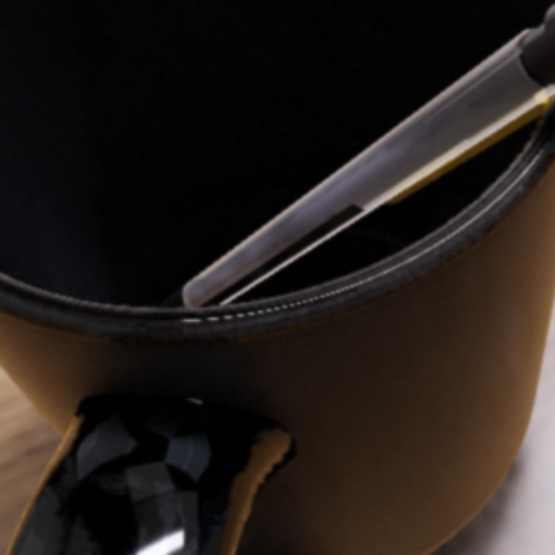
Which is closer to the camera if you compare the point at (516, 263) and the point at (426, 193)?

the point at (516, 263)

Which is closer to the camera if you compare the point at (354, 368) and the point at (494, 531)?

the point at (354, 368)

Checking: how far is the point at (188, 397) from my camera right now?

103 millimetres

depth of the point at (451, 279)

95 millimetres

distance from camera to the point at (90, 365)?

100 millimetres

